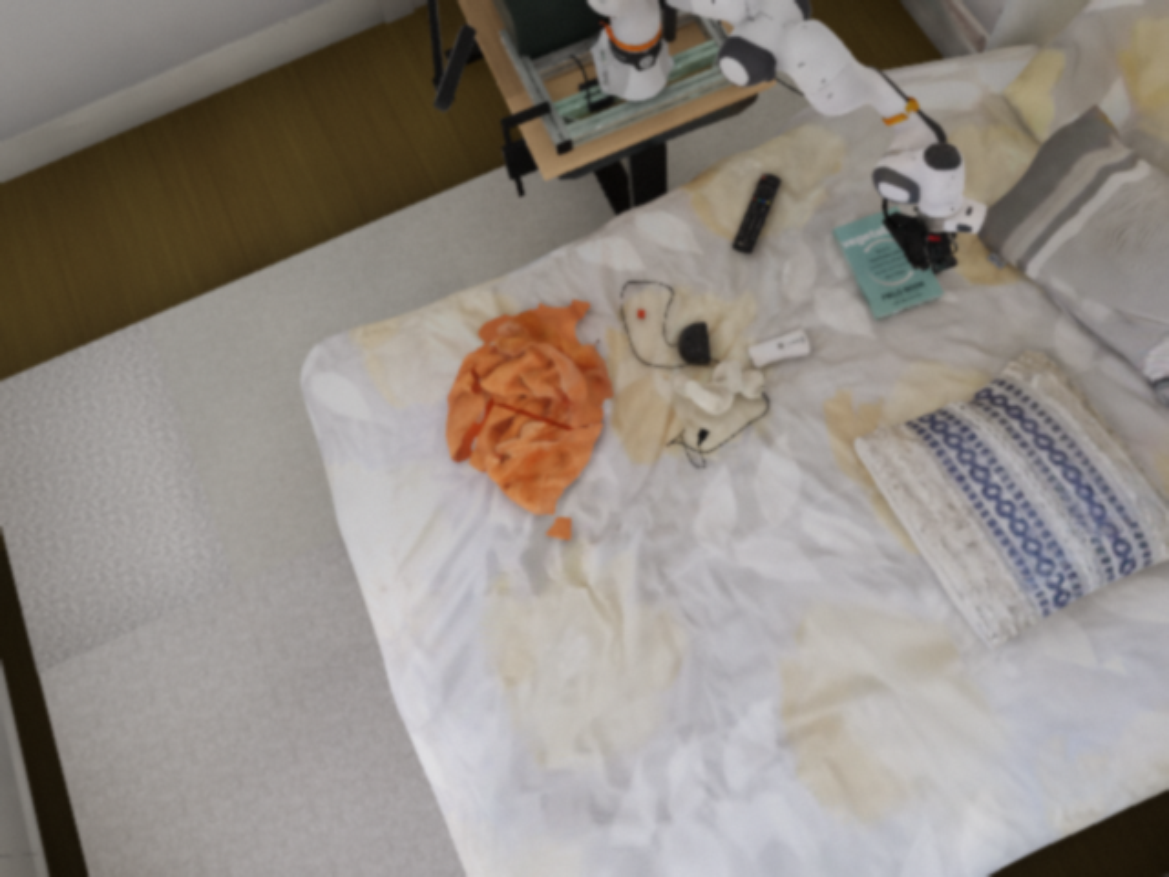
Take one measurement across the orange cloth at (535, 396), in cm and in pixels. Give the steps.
Physical size ~ 33.7 cm
Opposite edges: (460, 365), (602, 425)
Apparent size = sqrt((602 - 460)**2 + (425 - 365)**2) = 154 px
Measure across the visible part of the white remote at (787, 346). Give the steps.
Physical size ~ 13.3 cm
Opposite edges: (752, 360), (808, 339)
Apparent size = sqrt((808 - 752)**2 + (360 - 339)**2) = 60 px
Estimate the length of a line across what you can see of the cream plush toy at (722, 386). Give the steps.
Physical size ~ 17.6 cm
Opposite edges: (688, 398), (763, 373)
Apparent size = sqrt((763 - 688)**2 + (398 - 373)**2) = 79 px
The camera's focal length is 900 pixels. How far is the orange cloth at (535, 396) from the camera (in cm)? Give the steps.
Depth = focal length * physical size / apparent size = 900 * 33.7 / 154 = 196.9 cm
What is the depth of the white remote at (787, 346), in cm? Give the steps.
Depth = focal length * physical size / apparent size = 900 * 13.3 / 60 = 199.5 cm
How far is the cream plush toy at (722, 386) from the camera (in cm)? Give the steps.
Depth = focal length * physical size / apparent size = 900 * 17.6 / 79 = 200.5 cm
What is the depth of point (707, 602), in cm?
186.5
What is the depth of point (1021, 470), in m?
1.768
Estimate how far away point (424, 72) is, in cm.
317.9
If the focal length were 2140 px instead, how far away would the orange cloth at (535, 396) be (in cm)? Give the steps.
Depth = focal length * physical size / apparent size = 2140 * 33.7 / 154 = 468.3 cm
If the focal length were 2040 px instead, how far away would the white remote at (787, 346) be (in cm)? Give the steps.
Depth = focal length * physical size / apparent size = 2040 * 13.3 / 60 = 452.2 cm
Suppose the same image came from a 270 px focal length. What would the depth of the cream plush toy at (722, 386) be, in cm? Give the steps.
Depth = focal length * physical size / apparent size = 270 * 17.6 / 79 = 60.2 cm
